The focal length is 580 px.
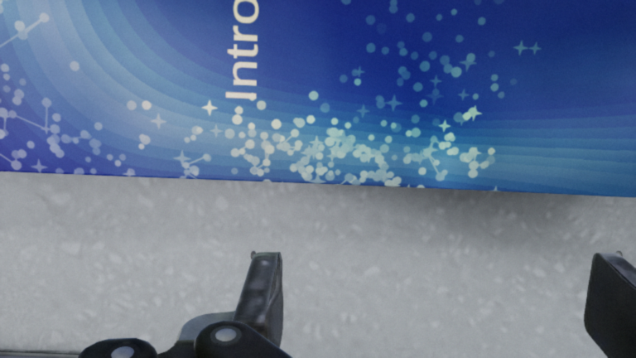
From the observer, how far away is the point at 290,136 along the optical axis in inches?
7.42

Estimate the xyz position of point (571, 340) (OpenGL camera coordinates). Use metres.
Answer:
(0.113, -0.071, -0.256)

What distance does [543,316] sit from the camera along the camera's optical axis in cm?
25.2

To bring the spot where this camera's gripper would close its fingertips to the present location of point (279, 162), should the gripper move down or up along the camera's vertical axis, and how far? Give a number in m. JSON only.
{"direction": "up", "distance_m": 0.031}

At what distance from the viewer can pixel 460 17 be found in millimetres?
178

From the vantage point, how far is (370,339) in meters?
0.253

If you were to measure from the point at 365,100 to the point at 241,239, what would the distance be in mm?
86

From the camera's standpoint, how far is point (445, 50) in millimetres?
181

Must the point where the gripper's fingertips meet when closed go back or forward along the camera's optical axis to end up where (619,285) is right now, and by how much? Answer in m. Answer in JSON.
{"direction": "back", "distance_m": 0.029}

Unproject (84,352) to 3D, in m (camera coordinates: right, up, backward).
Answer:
(-0.042, -0.032, -0.105)

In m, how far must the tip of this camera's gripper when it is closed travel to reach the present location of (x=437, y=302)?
0.085

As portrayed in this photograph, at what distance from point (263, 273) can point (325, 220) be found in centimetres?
9.6

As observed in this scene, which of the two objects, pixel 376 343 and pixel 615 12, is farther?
pixel 376 343

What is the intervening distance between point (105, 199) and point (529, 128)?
0.162 meters

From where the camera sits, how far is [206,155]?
19.0 centimetres

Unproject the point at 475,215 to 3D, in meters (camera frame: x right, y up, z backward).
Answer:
(0.065, -0.015, -0.236)

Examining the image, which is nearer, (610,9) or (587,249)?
(610,9)

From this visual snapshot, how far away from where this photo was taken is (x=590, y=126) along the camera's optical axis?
7.46 inches

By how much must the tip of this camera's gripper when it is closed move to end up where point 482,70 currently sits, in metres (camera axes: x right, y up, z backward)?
(0.020, 0.060, -0.013)

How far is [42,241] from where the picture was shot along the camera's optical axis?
0.236m

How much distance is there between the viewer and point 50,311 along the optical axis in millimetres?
246

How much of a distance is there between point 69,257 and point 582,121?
0.202m

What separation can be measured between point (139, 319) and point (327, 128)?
0.126 meters

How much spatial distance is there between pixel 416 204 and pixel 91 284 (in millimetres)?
140

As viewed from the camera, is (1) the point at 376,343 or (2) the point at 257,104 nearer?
(2) the point at 257,104
